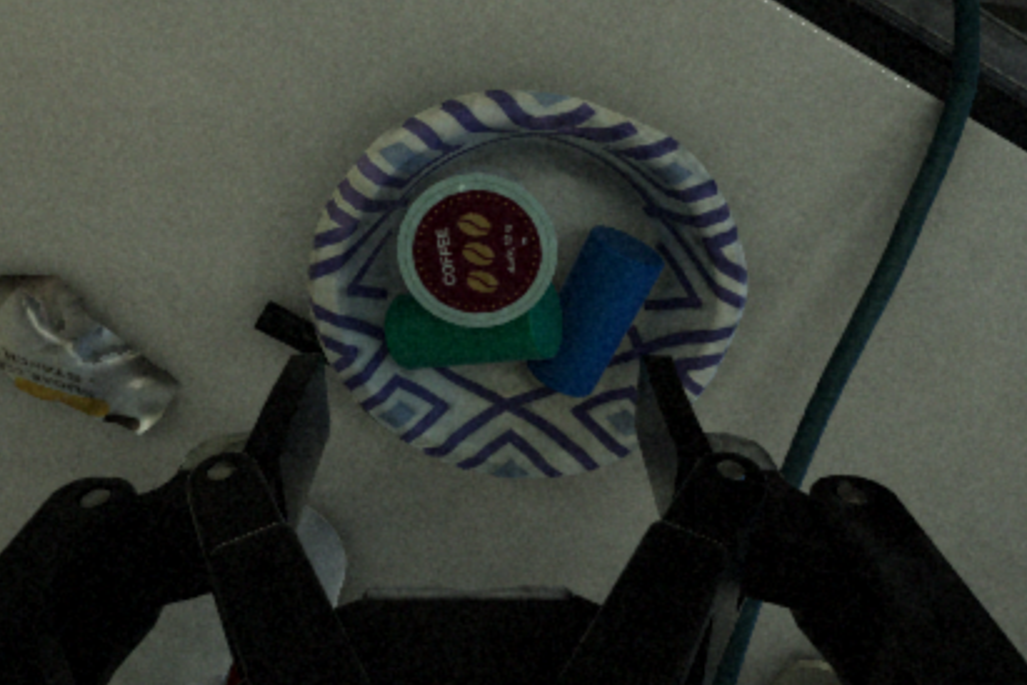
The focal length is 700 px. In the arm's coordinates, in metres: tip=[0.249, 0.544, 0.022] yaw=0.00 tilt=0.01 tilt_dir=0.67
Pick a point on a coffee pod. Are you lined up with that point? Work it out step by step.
Coffee pod: at (471, 278)
Going straight down, the gripper lands at: (483, 273)
Offset right in the image ≈ -0.004 m
Offset up in the image ≈ -0.002 m
Image right, in the arm's axes = (cos(yaw), sin(yaw)) = (cos(0.00), sin(0.00)) = (1.000, 0.000)
Image up, in the arm's axes = (-sin(yaw), cos(yaw)) = (0.000, 1.000)
Move = offset right × image right + offset up × image up = -0.004 × (1.000, 0.000) + (-0.002) × (0.000, 1.000) = (-0.004, -0.002) m
New position = tip + move = (0.249, 0.544) + (-0.004, -0.002) = (0.245, 0.542) m
Distance to move = √((-0.004)² + (-0.002)²) = 0.004 m
Lined up (within 0.02 m)? 0.004 < 0.02, so yes
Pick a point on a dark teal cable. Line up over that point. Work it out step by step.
Dark teal cable: at (808, 443)
Going straight down, the gripper lands at: (483, 273)
Offset right in the image ≈ 0.113 m
Offset up in the image ≈ -0.064 m
Image right, in the arm's axes = (cos(yaw), sin(yaw)) = (cos(0.00), sin(0.00)) = (1.000, 0.000)
Image up, in the arm's axes = (-sin(yaw), cos(yaw)) = (0.000, 1.000)
Move = offset right × image right + offset up × image up = 0.113 × (1.000, 0.000) + (-0.064) × (0.000, 1.000) = (0.113, -0.064) m
New position = tip + move = (0.249, 0.544) + (0.113, -0.064) = (0.362, 0.480) m
Distance to move = √(0.113² + (-0.064)²) = 0.130 m
Lined up already (within 0.02 m)? 0.130 ≥ 0.02, so no
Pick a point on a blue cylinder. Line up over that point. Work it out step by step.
Blue cylinder: at (615, 271)
Going straight down, the gripper lands at: (483, 273)
Offset right in the image ≈ 0.046 m
Offset up in the image ≈ -0.008 m
Image right, in the arm's axes = (cos(yaw), sin(yaw)) = (cos(0.00), sin(0.00)) = (1.000, 0.000)
Image up, in the arm's axes = (-sin(yaw), cos(yaw)) = (0.000, 1.000)
Move = offset right × image right + offset up × image up = 0.046 × (1.000, 0.000) + (-0.008) × (0.000, 1.000) = (0.046, -0.008) m
New position = tip + move = (0.249, 0.544) + (0.046, -0.008) = (0.295, 0.536) m
Distance to move = √(0.046² + (-0.008)²) = 0.047 m
Lined up already (within 0.02 m)? 0.047 ≥ 0.02, so no
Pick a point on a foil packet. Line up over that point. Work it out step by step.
Foil packet: at (46, 343)
Going straight down, the gripper lands at: (483, 273)
Offset right in the image ≈ -0.167 m
Offset up in the image ≈ -0.042 m
Image right, in the arm's axes = (cos(yaw), sin(yaw)) = (cos(0.00), sin(0.00)) = (1.000, 0.000)
Image up, in the arm's axes = (-sin(yaw), cos(yaw)) = (0.000, 1.000)
Move = offset right × image right + offset up × image up = -0.167 × (1.000, 0.000) + (-0.042) × (0.000, 1.000) = (-0.167, -0.042) m
New position = tip + move = (0.249, 0.544) + (-0.167, -0.042) = (0.082, 0.502) m
Distance to move = √((-0.167)² + (-0.042)²) = 0.172 m
Lined up already (within 0.02 m)? 0.172 ≥ 0.02, so no
